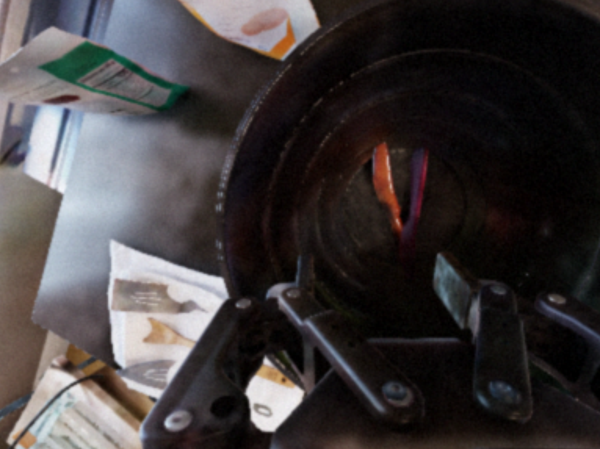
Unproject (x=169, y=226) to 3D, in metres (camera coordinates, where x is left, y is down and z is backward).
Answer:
(0.210, 0.006, -0.545)

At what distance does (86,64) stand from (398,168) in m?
0.38

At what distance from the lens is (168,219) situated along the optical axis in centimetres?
54.4

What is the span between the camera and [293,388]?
1.640 feet

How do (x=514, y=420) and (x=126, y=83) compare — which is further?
(x=126, y=83)

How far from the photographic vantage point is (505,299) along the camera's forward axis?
0.11 m

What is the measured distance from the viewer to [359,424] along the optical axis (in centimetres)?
6.8

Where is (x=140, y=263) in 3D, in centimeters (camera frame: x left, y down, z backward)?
(26.0, 6.8, -54.7)

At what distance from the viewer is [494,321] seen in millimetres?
95

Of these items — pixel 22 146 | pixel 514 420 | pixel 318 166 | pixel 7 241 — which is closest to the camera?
pixel 514 420

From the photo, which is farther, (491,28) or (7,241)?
(7,241)

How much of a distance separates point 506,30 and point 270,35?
318 mm

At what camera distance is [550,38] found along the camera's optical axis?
0.18 metres

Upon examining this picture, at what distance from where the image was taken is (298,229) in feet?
1.06

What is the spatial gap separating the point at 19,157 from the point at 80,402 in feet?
2.73

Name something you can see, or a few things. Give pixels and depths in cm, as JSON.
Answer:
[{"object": "purple plastic knife", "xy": [406, 254], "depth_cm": 41.1}, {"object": "white orange pouch", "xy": [245, 2], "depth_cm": 37.9}, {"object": "white green pouch", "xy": [63, 55], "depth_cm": 34.5}, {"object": "orange utensil", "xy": [378, 158], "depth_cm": 41.0}]

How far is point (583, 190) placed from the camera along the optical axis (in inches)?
8.70

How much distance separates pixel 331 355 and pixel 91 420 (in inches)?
30.15
